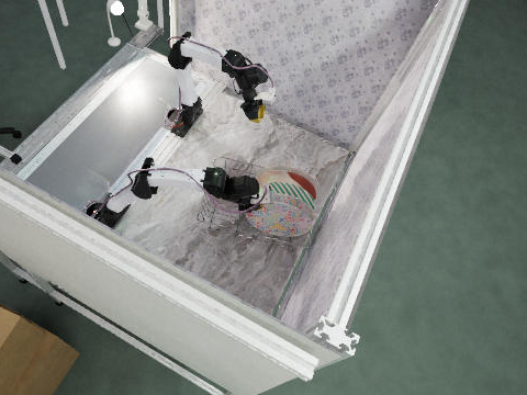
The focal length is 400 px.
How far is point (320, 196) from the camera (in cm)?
178.4
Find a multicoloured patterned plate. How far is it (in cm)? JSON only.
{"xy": [280, 215], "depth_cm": 149.8}
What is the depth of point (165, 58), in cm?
213.6
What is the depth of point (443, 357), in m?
2.259
